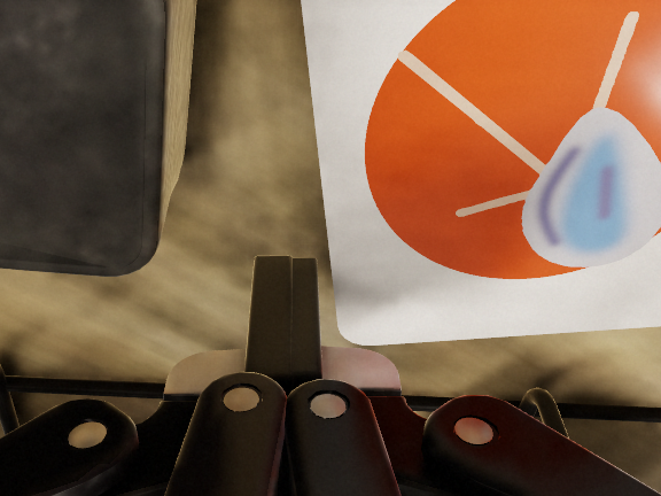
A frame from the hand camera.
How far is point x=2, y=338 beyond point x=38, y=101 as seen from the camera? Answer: By about 7.5 cm.
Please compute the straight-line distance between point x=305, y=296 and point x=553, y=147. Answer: Close to 4.7 cm.
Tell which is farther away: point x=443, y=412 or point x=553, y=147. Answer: The more distant is point x=553, y=147.
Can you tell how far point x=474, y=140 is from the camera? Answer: Looks like 11.1 cm.
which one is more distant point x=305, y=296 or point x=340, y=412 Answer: Point x=305, y=296 is farther.
